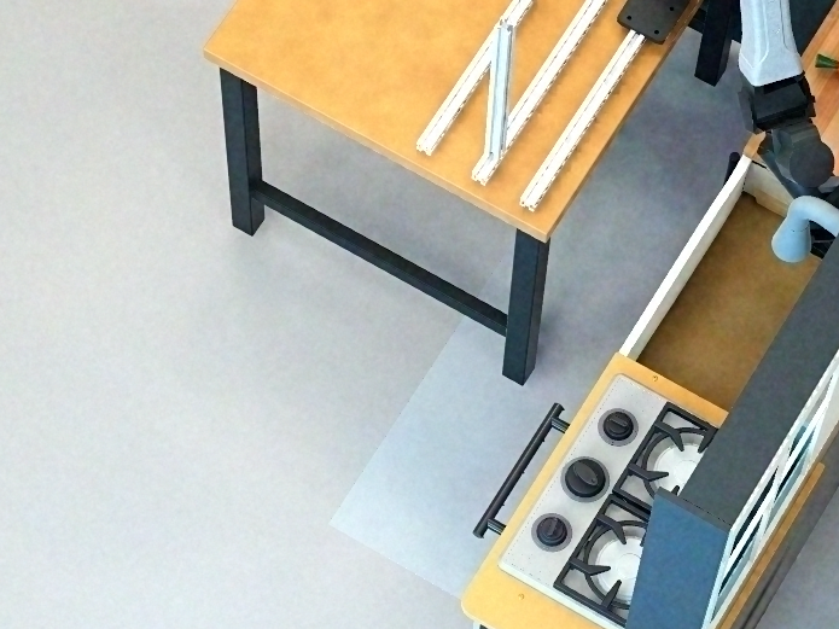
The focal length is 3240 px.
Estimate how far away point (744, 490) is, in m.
3.33
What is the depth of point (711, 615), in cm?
359.4
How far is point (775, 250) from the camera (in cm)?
387.9
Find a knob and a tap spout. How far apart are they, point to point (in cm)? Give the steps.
Knob: at (584, 471), depth ≈ 386.6 cm
Tap spout: at (794, 246), depth ≈ 384.9 cm
Offset across the image ≈ 36.5 cm
Depth offset = 386.6 - 384.9 = 1.7 cm
Distance = √(offset across the image² + depth offset²) = √(36.5² + 1.7²) = 36.5 cm
